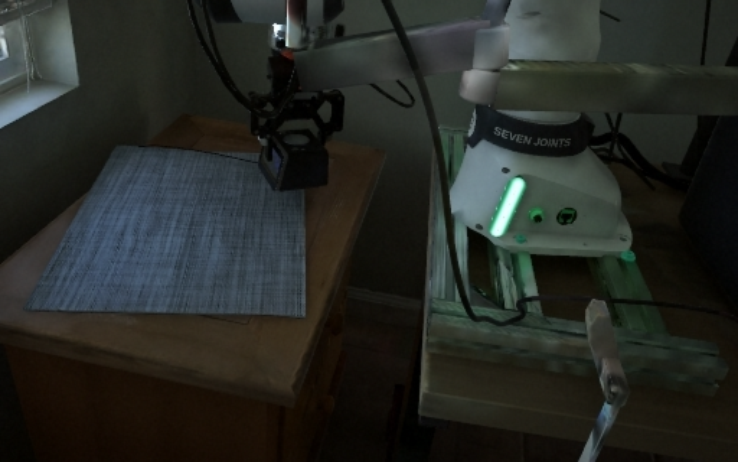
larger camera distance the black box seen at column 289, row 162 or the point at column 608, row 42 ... point at column 608, row 42
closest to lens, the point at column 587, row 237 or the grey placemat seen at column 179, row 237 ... point at column 587, row 237
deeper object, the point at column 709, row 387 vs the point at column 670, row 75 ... point at column 709, row 387
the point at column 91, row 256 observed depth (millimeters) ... 812
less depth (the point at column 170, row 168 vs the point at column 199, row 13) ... point at column 170, row 168
